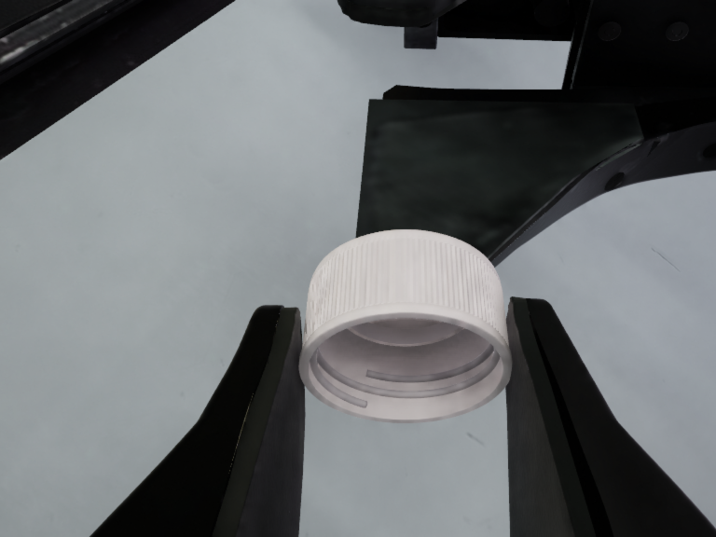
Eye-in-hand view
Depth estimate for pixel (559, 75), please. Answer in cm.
The range from the camera to pixel (559, 75) is 59.7 cm.
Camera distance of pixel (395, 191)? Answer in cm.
Seen from the camera, pixel (395, 191) lies at a depth of 19.2 cm.
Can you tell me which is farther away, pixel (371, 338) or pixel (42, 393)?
Looking at pixel (371, 338) and pixel (42, 393), the one further back is pixel (42, 393).
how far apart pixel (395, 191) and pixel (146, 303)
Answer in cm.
Pixel (395, 191) and pixel (146, 303) sit about 16.9 cm from each other.
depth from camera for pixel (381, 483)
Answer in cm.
Along the camera's viewing axis, pixel (381, 483) is 33.6 cm out.
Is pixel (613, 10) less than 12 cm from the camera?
No
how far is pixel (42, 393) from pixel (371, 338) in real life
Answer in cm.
Pixel (371, 338) and pixel (42, 393) sit about 20.3 cm from each other.
